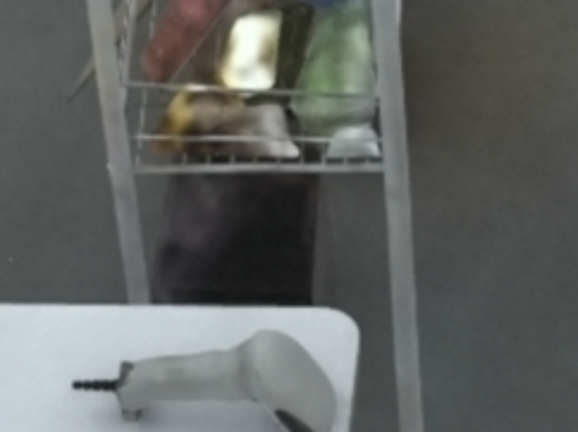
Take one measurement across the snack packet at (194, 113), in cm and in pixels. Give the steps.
Actual span ≈ 7.0 cm
Opposite edges: (165, 113), (241, 113)
Apparent span = 241 - 165 = 76 px
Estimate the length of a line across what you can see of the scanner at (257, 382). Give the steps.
Actual span ≈ 16.9 cm
Opposite edges: (119, 364), (336, 393)
Apparent span = sqrt((336 - 119)^2 + (393 - 364)^2) = 219 px
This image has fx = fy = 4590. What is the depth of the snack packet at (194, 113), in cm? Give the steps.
Distance = focal length * actual span / apparent span = 4590 * 7.0 / 76 = 422.8 cm
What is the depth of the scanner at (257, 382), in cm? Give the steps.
Distance = focal length * actual span / apparent span = 4590 * 16.9 / 219 = 354.2 cm
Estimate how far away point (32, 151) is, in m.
4.846
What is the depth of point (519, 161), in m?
4.734
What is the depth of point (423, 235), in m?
4.683
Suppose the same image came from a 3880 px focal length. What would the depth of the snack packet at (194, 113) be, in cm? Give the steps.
Distance = focal length * actual span / apparent span = 3880 * 7.0 / 76 = 357.4 cm
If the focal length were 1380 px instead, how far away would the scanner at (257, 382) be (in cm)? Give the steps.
Distance = focal length * actual span / apparent span = 1380 * 16.9 / 219 = 106.5 cm
